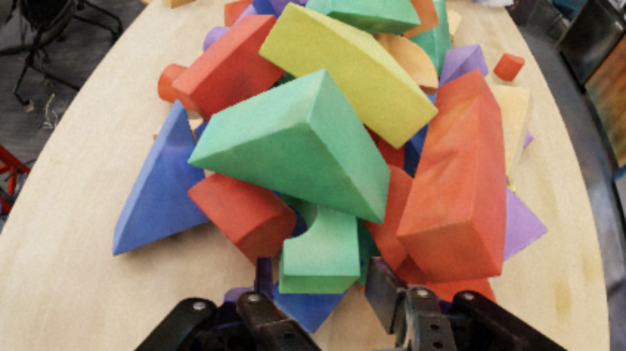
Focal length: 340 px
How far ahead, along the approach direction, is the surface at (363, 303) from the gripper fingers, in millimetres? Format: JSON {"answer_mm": 45}
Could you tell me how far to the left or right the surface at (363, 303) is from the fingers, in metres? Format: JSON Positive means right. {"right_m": 0.04}
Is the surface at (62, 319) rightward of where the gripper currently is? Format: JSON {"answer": false}
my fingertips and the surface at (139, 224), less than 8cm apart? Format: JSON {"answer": false}
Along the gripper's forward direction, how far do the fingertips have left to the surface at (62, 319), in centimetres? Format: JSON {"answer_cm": 3}
